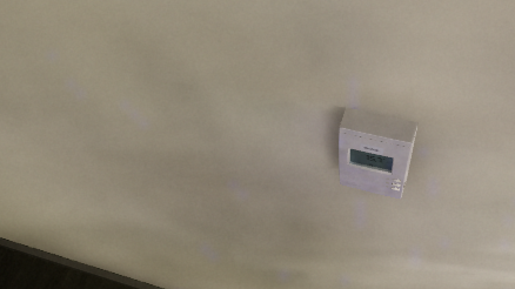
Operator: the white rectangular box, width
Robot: Approximately 7 centimeters.
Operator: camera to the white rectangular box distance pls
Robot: The white rectangular box sits about 53 centimeters away.
